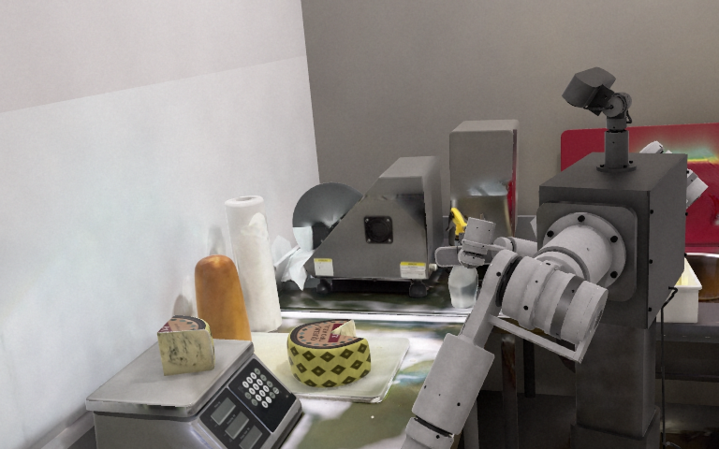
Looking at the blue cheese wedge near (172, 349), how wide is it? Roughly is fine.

0.1 m

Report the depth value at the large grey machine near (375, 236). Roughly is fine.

2.2 m

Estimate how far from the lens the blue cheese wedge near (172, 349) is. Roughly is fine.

1.4 m

